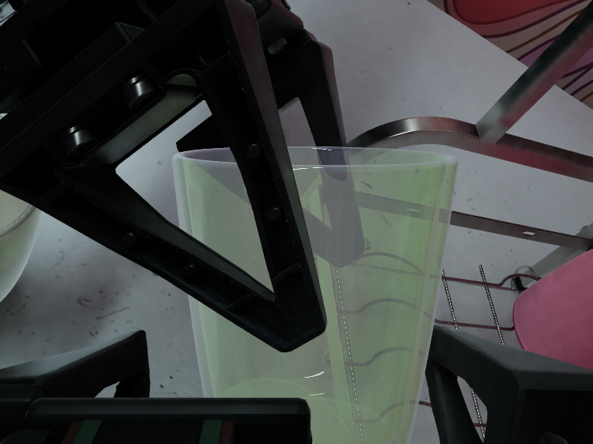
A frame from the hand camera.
alignment offset from the tool axis to the silver dish rack located at column 559, row 53: right 0.132 metres, then up 0.079 metres
distance from fingertips to the point at column 157, row 148: 0.290 metres
lens-to-silver dish rack located at column 559, row 53 distance: 0.316 metres
tool tip to the point at column 44, row 304: 0.215 metres
